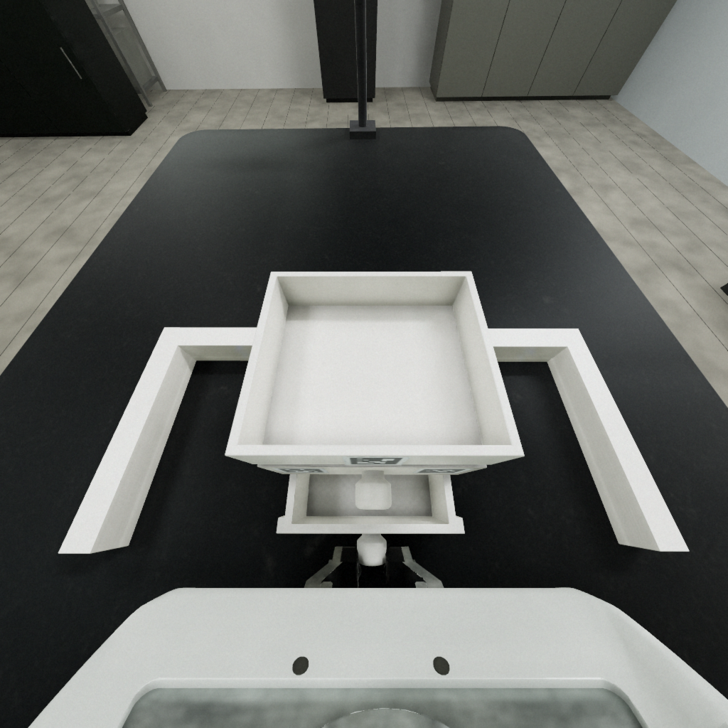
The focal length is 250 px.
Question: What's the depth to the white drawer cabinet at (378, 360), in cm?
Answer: 13.9 cm

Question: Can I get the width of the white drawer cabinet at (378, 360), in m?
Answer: 0.111 m

